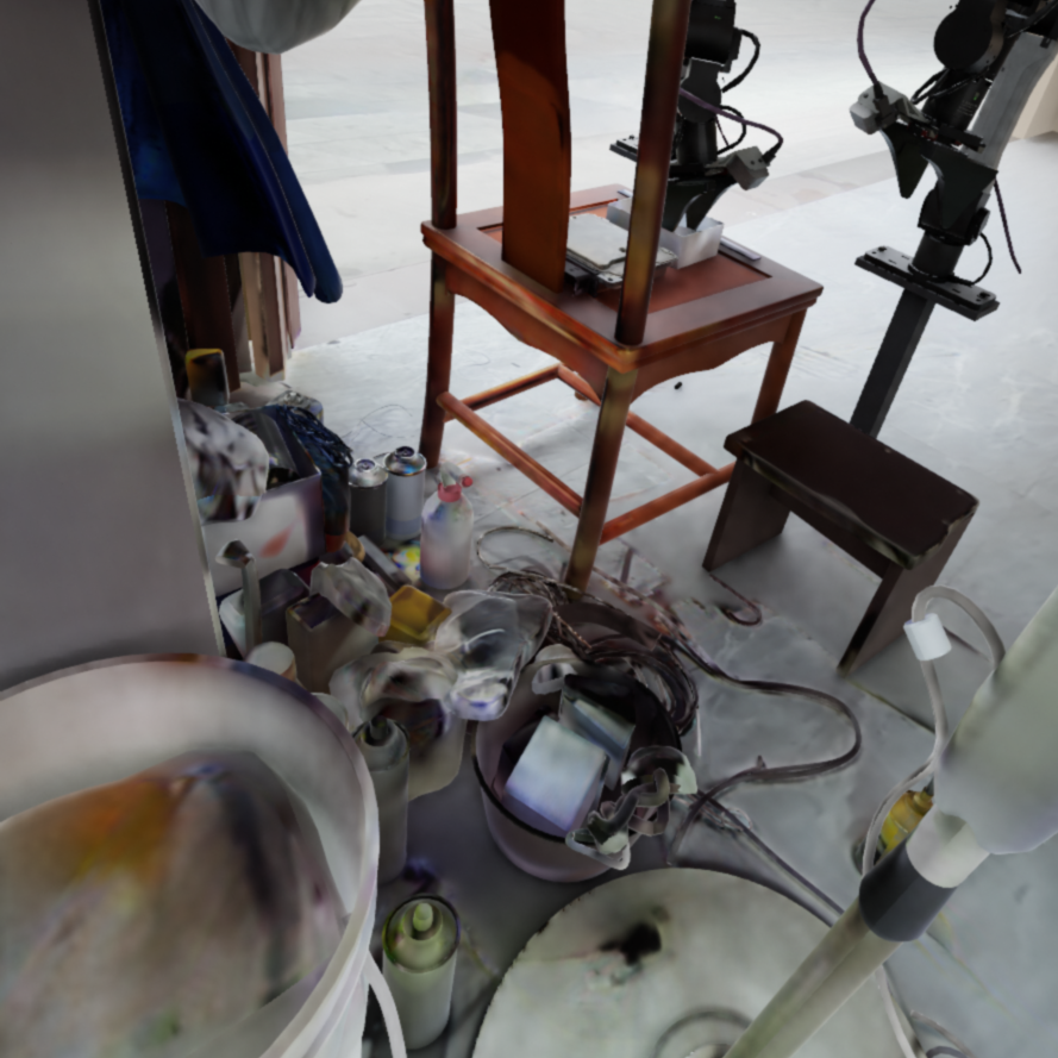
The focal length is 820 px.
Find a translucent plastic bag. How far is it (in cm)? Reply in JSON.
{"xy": [473, 645], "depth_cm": 93.5}
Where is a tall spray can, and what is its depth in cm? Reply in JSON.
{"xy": [419, 978], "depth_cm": 66.0}
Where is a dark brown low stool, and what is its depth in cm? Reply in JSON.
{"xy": [843, 496], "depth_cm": 110.2}
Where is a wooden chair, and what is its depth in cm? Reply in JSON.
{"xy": [694, 323], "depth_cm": 104.7}
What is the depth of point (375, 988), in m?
0.568
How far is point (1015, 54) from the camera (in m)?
1.078
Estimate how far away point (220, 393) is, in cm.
130.2
